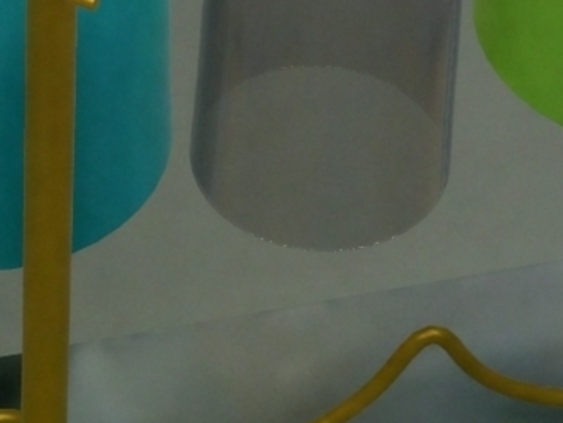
1. Who is nearer to the camera, the point at 538,25 or the point at 483,367?
point at 538,25
2. Please compute the straight-line distance between the point at 383,336 and the point at 518,362. I need it in cm.
3.5
3. How far is the point at 383,336 from me, looking through this camera (cm)?
108.6
4. For this image, determine the depth of the point at 235,355. I need it in cm.
107.9
